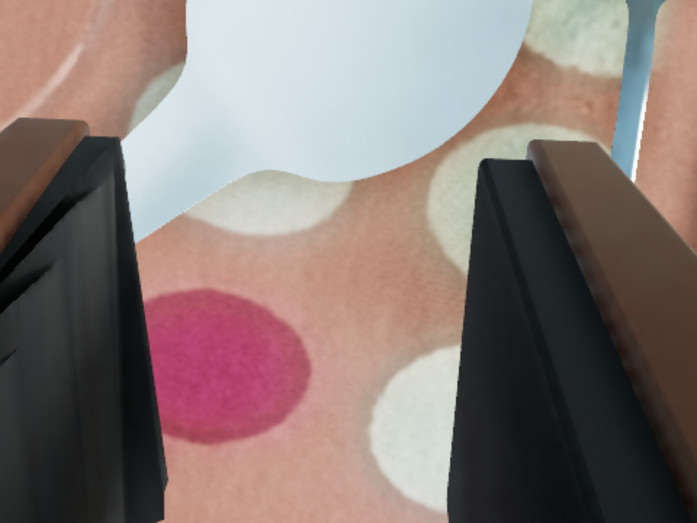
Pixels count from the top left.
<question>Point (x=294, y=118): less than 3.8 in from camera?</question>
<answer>no</answer>
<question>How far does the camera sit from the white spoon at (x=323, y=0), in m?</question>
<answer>0.197</answer>
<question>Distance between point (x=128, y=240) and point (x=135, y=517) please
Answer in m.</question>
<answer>0.019</answer>
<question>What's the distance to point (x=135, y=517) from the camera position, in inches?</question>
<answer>2.7</answer>
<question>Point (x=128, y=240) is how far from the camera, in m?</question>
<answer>0.063</answer>
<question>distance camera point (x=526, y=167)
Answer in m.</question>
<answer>0.060</answer>
